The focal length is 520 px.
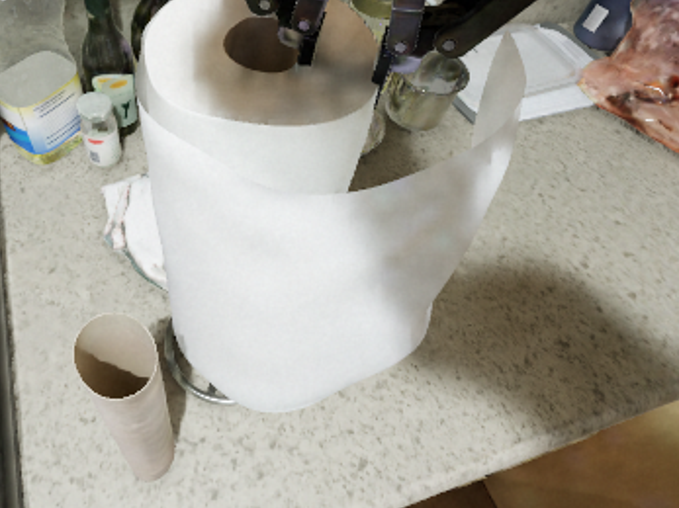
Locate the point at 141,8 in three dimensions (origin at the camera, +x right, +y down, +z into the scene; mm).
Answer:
(-217, -270, 519)

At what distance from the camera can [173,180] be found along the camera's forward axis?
22.6 cm

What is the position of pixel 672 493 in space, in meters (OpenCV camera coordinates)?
(0.454, 0.337, 0.880)

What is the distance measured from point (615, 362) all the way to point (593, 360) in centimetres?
2.4

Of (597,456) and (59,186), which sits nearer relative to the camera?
(59,186)

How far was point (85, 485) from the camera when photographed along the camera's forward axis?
454 mm

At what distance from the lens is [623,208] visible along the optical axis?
2.630 feet

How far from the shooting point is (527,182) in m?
0.79

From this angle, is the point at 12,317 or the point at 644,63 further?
the point at 644,63

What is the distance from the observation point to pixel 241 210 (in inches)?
8.47

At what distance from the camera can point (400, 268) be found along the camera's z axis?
11.84 inches

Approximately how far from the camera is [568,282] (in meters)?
0.71

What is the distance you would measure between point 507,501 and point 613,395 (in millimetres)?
722

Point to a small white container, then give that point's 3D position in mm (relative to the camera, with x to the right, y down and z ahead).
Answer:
(106, 153), at (-300, -129, 609)

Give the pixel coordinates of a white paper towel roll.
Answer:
(243, 124)

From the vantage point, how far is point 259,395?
39.3 cm

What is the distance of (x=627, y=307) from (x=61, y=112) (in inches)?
28.74

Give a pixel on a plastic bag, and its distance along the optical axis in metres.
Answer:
(666, 75), 0.867 metres

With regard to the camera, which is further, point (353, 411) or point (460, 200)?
point (353, 411)

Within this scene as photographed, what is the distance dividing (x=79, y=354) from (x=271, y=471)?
29.6cm
